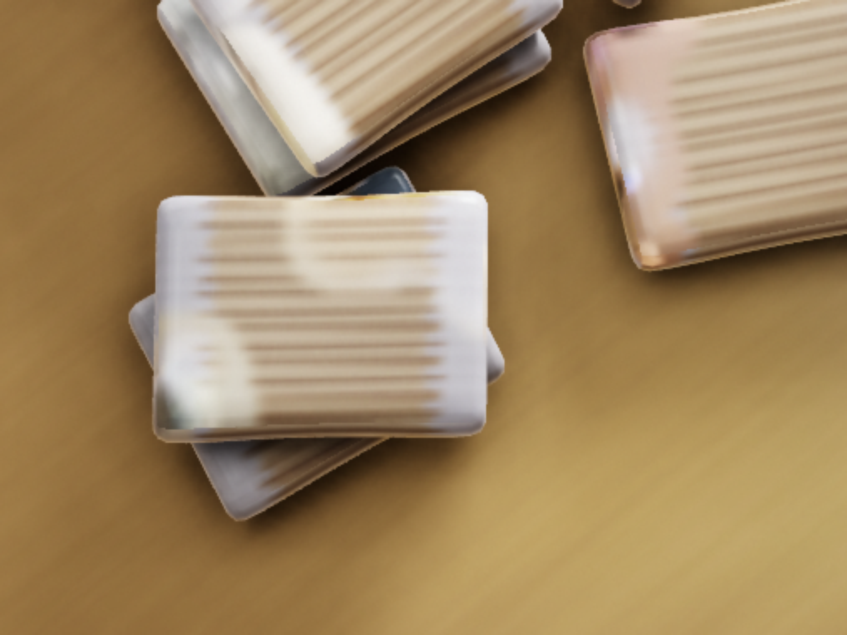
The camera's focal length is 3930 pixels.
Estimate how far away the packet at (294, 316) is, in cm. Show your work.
True size ≈ 7.2 cm
Endpoints: (155, 319), (487, 313)
Size in pixels = √((487 − 155)² + (319 − 313)²) = 332 px
Depth = focal length × true size ÷ size in pixels = 3930 × 7.2 ÷ 332 = 85.2 cm
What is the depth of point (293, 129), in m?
0.858
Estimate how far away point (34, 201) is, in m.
0.884
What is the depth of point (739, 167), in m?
0.878
